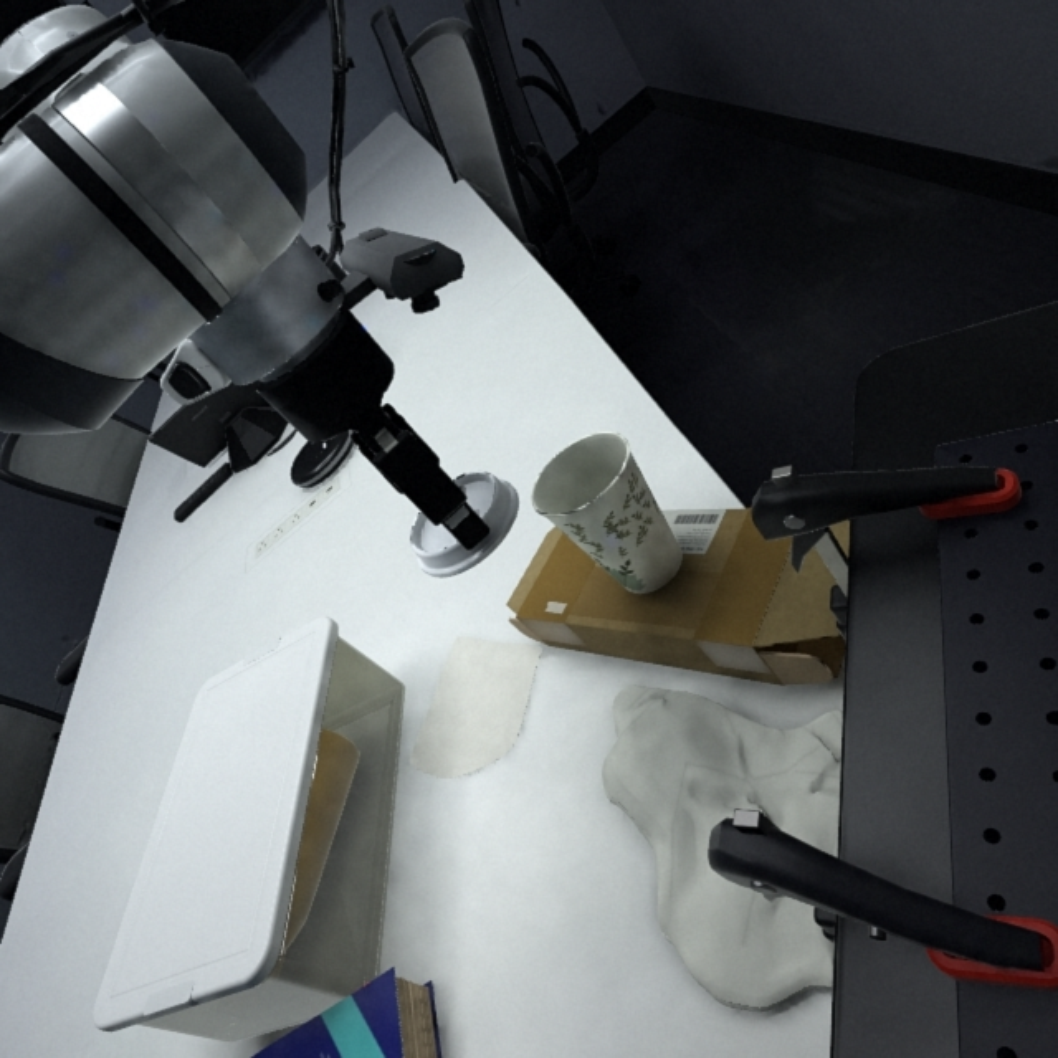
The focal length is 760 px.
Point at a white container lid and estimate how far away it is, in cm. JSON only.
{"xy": [273, 696], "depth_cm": 72.6}
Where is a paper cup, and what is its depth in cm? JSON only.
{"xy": [590, 486], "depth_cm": 62.4}
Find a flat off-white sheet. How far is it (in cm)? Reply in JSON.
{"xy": [481, 681], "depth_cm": 75.6}
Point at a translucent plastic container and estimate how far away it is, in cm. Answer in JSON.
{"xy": [329, 911], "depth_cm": 60.3}
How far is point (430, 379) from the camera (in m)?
1.276
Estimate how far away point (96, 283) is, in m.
0.292
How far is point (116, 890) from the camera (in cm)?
92.4
